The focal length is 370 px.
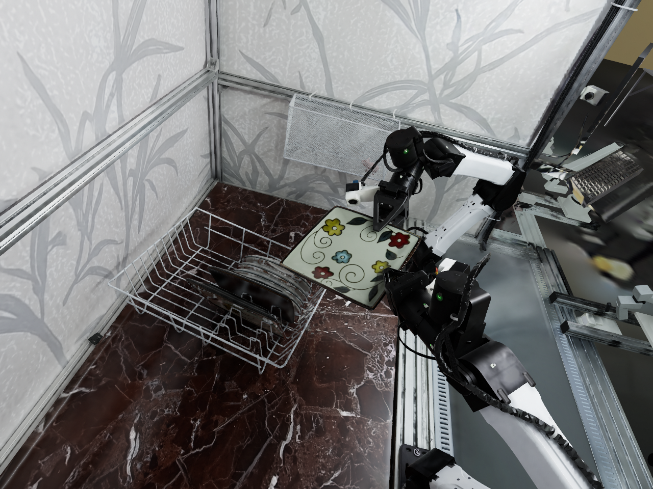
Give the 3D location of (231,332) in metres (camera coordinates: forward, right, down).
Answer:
(0.933, -0.238, 0.221)

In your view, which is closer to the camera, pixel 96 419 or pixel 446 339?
pixel 446 339

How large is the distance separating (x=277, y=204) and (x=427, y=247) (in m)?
0.562

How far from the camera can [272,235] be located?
1215 mm

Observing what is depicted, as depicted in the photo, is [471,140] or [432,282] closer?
[432,282]

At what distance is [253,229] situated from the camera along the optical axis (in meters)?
1.217

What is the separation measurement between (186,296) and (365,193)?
1.791 feet

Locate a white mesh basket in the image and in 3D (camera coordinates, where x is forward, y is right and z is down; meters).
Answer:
(288, 125), at (1.121, -0.115, -0.360)

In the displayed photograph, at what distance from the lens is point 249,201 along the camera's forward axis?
1317 millimetres

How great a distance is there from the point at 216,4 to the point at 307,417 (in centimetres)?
111.3

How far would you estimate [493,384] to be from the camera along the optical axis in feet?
1.499

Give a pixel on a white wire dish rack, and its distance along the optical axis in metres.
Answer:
(265,360), 0.772 metres

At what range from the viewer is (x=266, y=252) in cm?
115.4

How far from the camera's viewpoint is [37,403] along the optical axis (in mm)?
757

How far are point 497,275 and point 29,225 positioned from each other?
50.13 inches

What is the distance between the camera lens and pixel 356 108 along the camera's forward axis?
1.144 metres

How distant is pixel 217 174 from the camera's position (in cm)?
140.2

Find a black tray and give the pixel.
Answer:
[232,299]

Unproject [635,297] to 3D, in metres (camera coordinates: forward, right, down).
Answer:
(1.066, 0.888, 0.153)

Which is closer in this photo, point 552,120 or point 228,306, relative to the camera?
point 228,306
